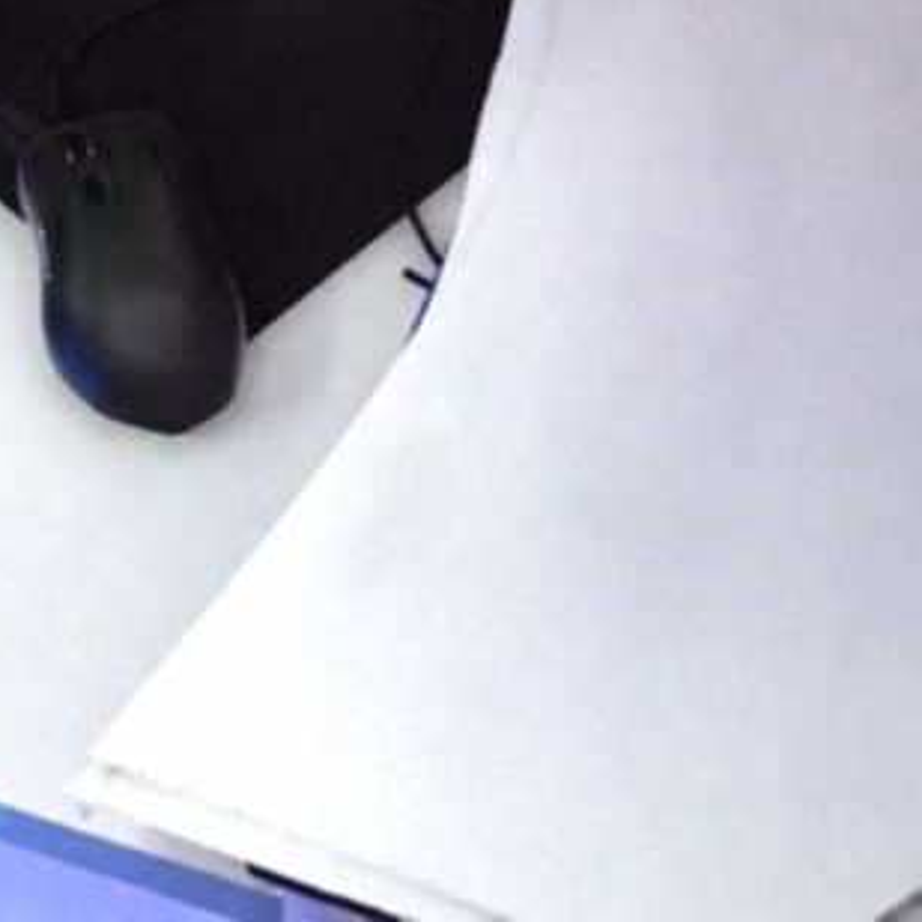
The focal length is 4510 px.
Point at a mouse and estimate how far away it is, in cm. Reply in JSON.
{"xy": [147, 219], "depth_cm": 149.5}
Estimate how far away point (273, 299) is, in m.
1.524
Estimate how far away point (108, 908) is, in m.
2.232
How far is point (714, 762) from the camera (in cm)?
126.8
